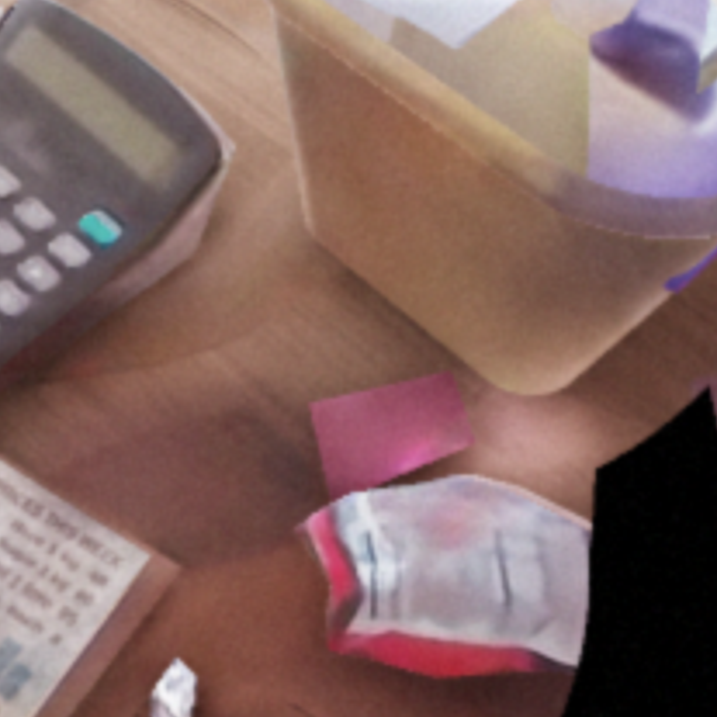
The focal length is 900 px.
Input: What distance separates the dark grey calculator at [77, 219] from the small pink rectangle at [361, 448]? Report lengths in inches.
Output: about 5.2 in
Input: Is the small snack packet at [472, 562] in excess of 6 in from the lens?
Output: yes
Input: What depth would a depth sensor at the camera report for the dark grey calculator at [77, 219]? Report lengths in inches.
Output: about 12.9 in
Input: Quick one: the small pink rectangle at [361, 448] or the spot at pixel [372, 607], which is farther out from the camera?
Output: the small pink rectangle at [361, 448]
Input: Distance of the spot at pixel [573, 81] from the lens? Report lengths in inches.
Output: about 12.0 in
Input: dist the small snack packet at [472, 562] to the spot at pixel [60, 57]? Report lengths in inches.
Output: about 9.9 in
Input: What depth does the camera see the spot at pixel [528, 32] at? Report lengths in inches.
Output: about 12.4 in
